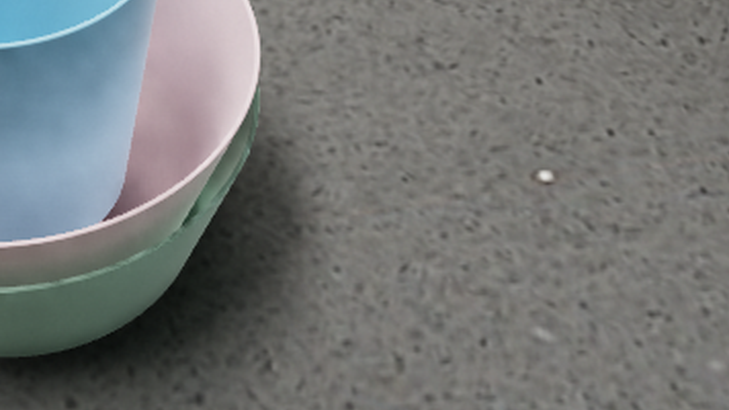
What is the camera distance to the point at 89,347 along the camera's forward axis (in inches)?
15.21

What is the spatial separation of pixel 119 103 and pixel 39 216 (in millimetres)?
34

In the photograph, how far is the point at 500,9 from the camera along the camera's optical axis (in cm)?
47.5

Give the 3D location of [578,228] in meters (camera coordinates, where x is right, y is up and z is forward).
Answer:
(0.056, -0.006, 0.423)

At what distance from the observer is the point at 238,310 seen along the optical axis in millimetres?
397

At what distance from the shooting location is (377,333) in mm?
396

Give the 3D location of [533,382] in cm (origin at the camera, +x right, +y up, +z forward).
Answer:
(4.1, -4.3, 39.0)

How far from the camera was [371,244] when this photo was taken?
0.413 metres

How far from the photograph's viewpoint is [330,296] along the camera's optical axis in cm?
40.2

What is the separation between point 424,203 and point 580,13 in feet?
0.302

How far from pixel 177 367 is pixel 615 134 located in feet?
0.465

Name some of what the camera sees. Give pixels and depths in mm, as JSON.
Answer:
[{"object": "green bowl", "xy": [72, 306], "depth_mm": 356}]

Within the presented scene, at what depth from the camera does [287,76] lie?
450 mm

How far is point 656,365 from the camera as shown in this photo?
39.6 centimetres
